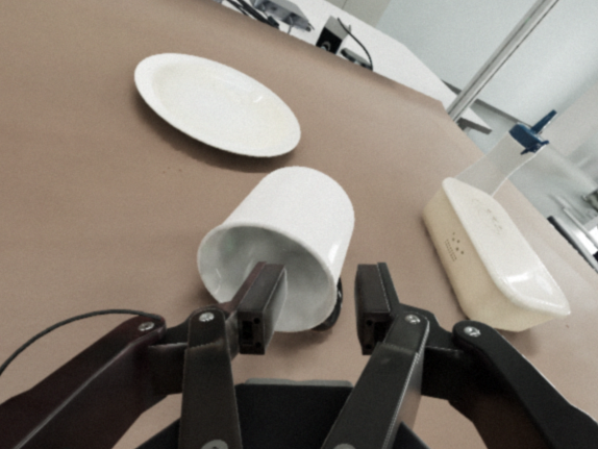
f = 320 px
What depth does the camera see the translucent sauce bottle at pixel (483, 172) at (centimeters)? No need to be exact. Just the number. 49
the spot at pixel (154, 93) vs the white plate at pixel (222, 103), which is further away white plate at pixel (222, 103)
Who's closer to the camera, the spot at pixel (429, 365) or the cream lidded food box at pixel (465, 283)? spot at pixel (429, 365)
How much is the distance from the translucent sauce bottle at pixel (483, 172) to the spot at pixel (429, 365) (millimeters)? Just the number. 482
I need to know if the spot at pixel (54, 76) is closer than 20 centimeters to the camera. no
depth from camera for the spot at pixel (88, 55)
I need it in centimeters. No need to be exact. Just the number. 35
